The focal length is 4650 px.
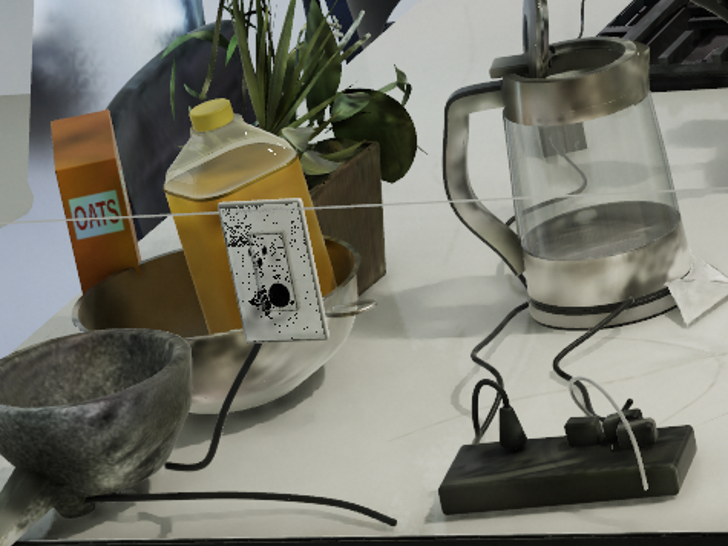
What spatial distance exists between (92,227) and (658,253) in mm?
533

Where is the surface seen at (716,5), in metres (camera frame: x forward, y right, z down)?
(4.432, 0.336, -0.255)

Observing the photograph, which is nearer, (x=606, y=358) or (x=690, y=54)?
(x=606, y=358)

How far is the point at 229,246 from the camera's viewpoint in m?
3.854

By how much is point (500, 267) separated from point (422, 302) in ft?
0.323

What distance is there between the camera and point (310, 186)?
441.0 cm

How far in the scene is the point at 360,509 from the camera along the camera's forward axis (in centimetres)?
394.6

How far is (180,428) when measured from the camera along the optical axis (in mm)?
4080

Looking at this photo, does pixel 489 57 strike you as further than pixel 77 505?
Yes

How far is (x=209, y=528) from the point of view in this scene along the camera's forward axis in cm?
400.2

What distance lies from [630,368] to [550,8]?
1196 millimetres

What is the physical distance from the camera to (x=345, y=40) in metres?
4.539

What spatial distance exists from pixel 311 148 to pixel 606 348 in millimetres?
412

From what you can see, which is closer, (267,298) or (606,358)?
(267,298)

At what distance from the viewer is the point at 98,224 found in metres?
4.364

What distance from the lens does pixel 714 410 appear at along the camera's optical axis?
403.5 centimetres

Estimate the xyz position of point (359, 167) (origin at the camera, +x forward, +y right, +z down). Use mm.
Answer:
(4470, -4, -101)
